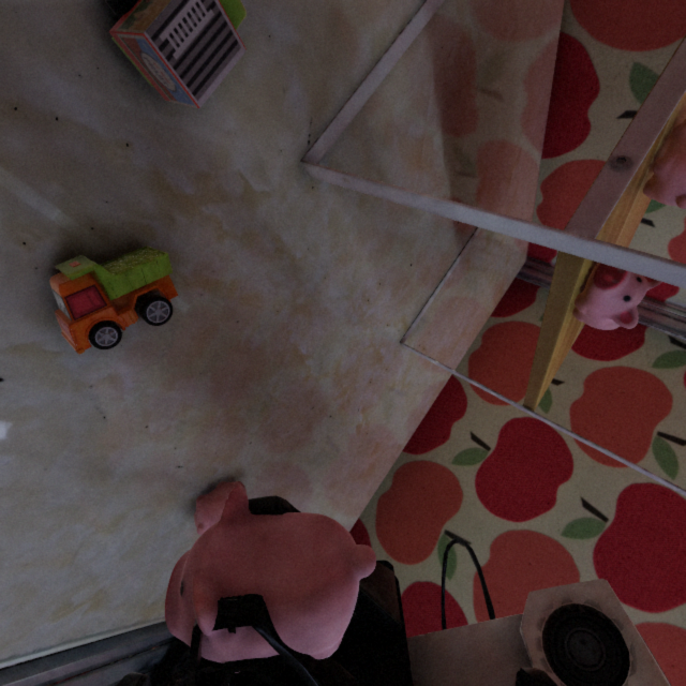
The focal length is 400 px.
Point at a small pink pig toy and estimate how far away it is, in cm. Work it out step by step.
Position in the image: (251, 554)
Edges: (187, 551), (348, 625)
Apparent size = sqrt((348 - 187)^2 + (625 - 551)^2) = 177 px
True size: about 4.0 cm
Distance from the camera = focal length * true size / apparent size = 400 * 4.0 / 177 = 9.0 cm
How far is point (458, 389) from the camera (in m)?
0.806
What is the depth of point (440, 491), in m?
0.739
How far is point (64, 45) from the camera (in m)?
0.135
